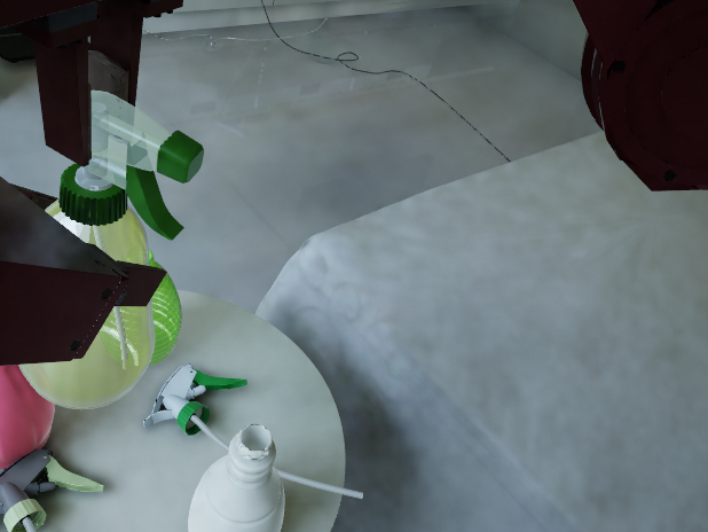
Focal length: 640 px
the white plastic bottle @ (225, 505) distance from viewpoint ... 18.8 in
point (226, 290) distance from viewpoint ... 52.8 in
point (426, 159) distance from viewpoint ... 77.0 in
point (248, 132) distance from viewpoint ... 71.4 in
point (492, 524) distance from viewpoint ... 27.9 in
